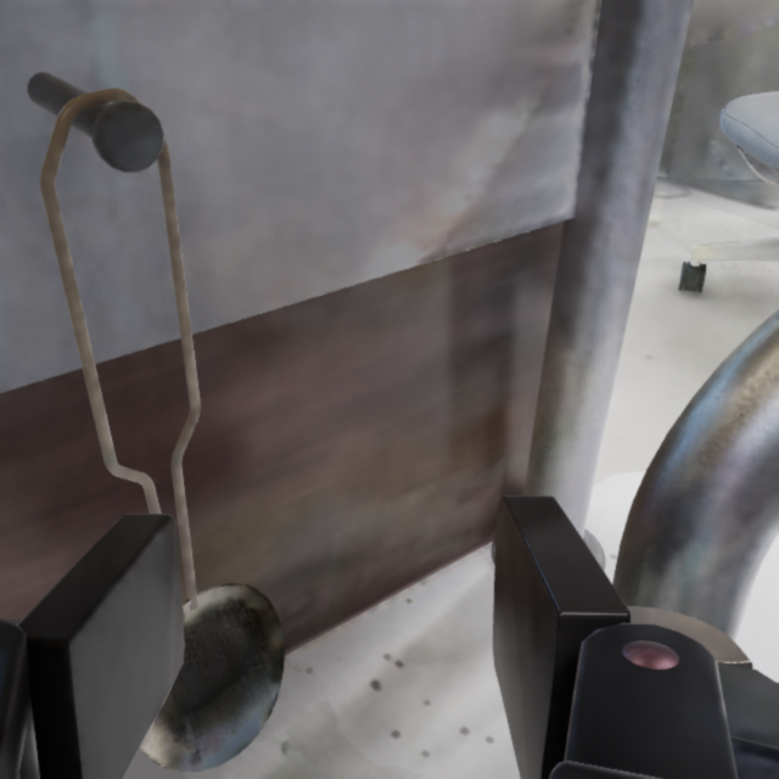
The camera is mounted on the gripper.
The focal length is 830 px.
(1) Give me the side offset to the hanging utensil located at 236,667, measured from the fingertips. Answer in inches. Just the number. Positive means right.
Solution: -1.1
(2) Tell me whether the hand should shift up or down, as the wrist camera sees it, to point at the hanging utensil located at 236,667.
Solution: down
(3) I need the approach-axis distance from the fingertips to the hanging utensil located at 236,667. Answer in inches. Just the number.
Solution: 2.6
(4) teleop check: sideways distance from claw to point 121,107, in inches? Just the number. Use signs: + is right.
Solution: -1.2
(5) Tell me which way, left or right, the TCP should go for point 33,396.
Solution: left
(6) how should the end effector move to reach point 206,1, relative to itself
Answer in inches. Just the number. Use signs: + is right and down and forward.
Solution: (-1.1, -3.6, 2.2)
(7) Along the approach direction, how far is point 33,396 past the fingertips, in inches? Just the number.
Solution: 3.2
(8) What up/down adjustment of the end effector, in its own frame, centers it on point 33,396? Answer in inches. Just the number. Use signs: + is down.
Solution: -0.4
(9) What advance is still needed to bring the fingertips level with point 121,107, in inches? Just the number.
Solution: 0.4
